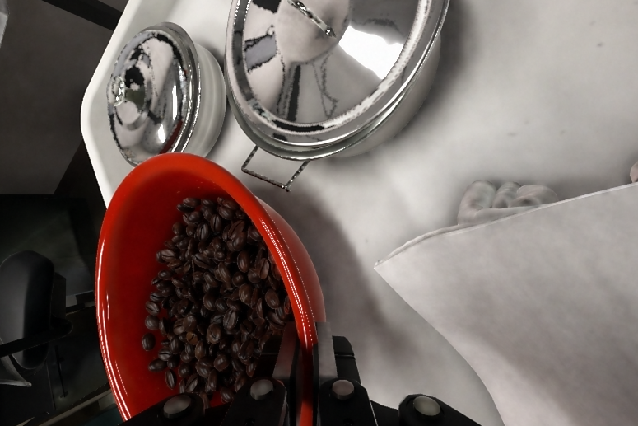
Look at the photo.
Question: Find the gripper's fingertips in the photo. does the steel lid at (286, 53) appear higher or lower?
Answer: higher

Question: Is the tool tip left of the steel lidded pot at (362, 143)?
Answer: yep

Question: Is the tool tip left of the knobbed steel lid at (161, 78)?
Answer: nope

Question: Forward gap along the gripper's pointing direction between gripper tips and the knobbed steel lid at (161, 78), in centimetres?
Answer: 5.9

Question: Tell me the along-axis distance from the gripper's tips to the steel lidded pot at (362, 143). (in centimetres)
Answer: 0.9

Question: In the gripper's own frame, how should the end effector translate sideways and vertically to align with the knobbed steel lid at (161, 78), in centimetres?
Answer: left by 8.8; up by 12.9

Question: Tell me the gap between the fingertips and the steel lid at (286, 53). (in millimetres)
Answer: 118

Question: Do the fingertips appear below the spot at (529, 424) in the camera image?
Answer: nope

